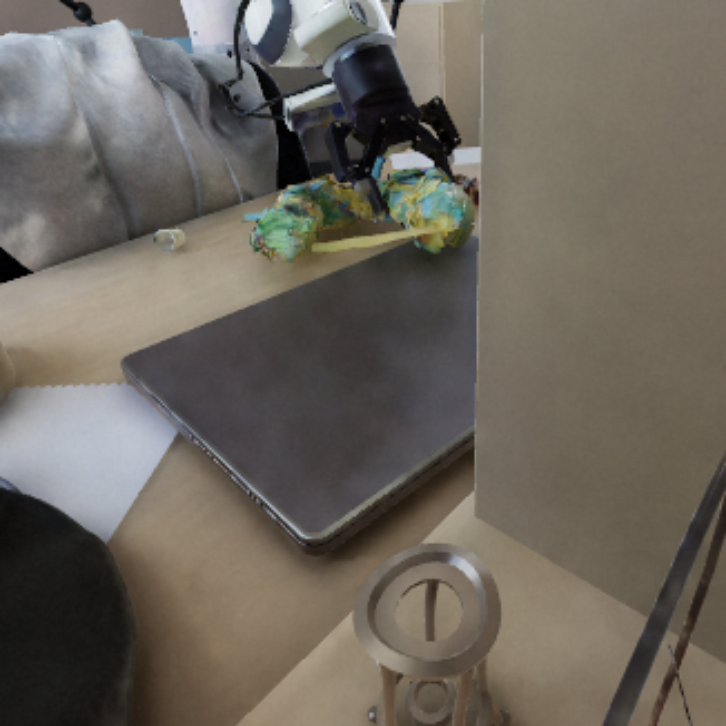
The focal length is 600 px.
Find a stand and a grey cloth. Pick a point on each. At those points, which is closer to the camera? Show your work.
Stand: pixel (426, 666), depth: about 15.7 cm
Grey cloth: pixel (30, 177), depth: about 62.7 cm
Compare the depths: 15.7 < 62.7
Closer: stand
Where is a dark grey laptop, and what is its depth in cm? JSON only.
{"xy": [335, 357], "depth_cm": 42.7}
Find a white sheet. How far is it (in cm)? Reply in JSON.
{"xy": [25, 446], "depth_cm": 38.6}
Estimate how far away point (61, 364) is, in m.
0.47
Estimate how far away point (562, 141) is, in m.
0.18
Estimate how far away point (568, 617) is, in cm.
25.0
